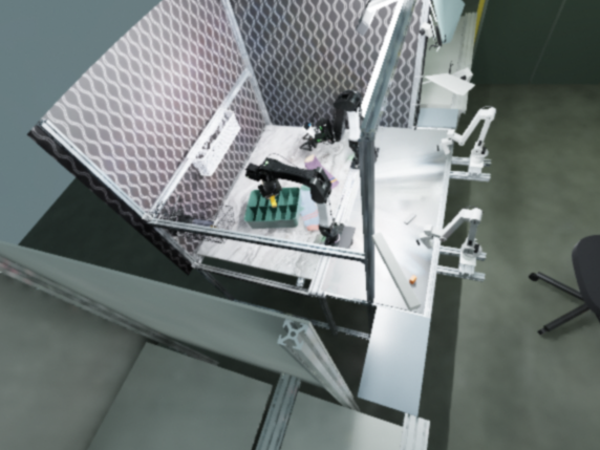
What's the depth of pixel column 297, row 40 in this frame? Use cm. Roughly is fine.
181 centimetres.
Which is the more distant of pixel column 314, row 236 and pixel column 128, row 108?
Pixel column 314, row 236.
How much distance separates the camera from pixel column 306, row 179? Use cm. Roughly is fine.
128 centimetres.
